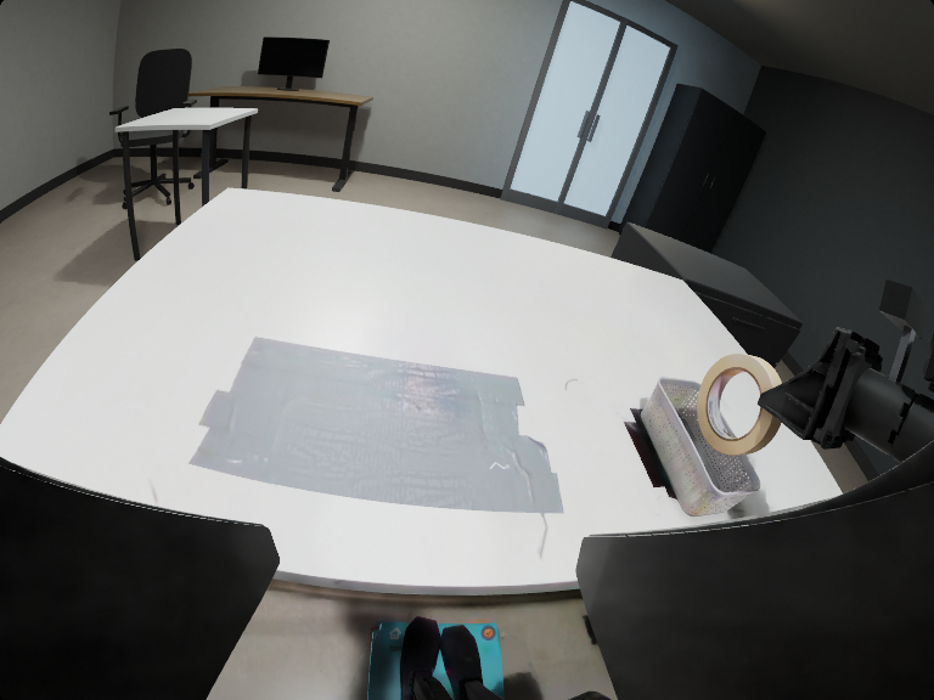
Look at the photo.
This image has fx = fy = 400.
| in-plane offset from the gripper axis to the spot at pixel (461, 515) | right: 1 centimeter / down: 16 centimeters |
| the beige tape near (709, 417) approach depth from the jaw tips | 29 centimeters |
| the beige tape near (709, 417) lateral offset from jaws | right: 28 centimeters |
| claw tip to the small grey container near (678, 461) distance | 42 centimeters |
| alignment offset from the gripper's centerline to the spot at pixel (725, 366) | right: 30 centimeters / down: 6 centimeters |
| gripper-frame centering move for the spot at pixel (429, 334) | left: 4 centimeters / down: 6 centimeters |
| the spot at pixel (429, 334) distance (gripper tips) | 44 centimeters |
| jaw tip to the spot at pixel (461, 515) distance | 27 centimeters |
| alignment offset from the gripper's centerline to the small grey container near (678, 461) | right: 25 centimeters / down: 17 centimeters |
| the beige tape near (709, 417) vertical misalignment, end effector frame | down: 12 centimeters |
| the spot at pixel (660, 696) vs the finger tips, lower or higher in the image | lower |
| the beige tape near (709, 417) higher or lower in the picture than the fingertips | higher |
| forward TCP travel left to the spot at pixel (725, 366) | 30 centimeters |
